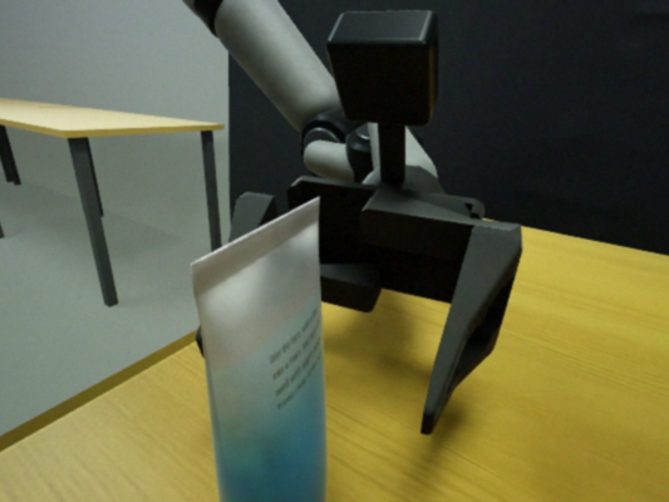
**Out of the point at column 434, row 367 and the point at column 394, row 280, which is closer in?
(A) the point at column 434, row 367
(B) the point at column 394, row 280**
A

**Out of the point at column 439, row 289 and the point at column 426, row 52, which is closer in?
(A) the point at column 439, row 289
(B) the point at column 426, row 52**
B

**Out of the point at column 299, row 459 and the point at column 234, row 323, which is closer in?
(A) the point at column 234, row 323
(B) the point at column 299, row 459**
A

**I need the actual distance from the point at column 234, row 323 to the point at column 226, row 267, not the on-screen one. (Unit: centimetres) A rough figure will do.**
1 cm.

**Report the depth value at the point at column 226, row 267.
(A) 4 cm
(B) 7 cm
(C) 15 cm
(D) 29 cm**
B

